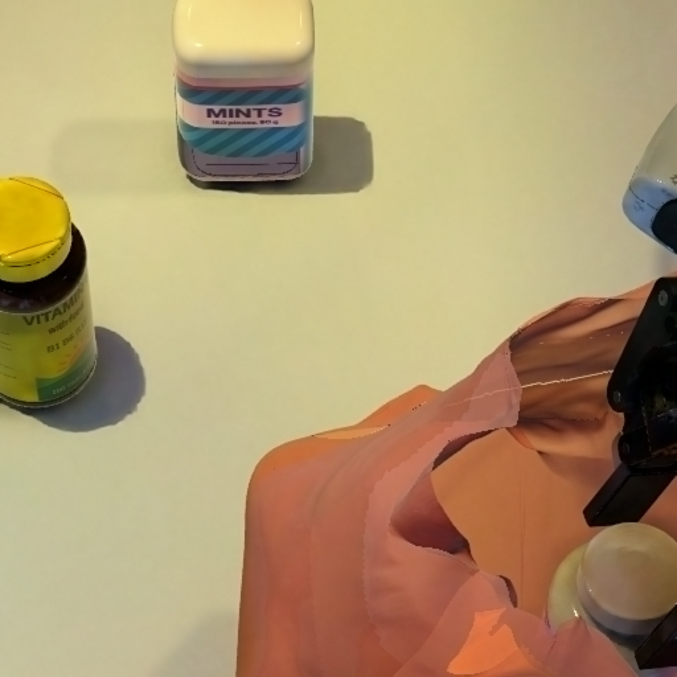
(1) distance camera the blue mint box at (241, 102)
In centimeters, please.
Solution: approx. 108.8 cm
(2) distance camera the spot at (296, 193)
In centimeters, please.
Solution: approx. 114.1 cm
(3) distance camera the spot at (415, 122)
In centimeters, please.
Solution: approx. 116.3 cm
(4) distance camera the spot at (356, 142)
In centimeters, please.
Solution: approx. 115.6 cm
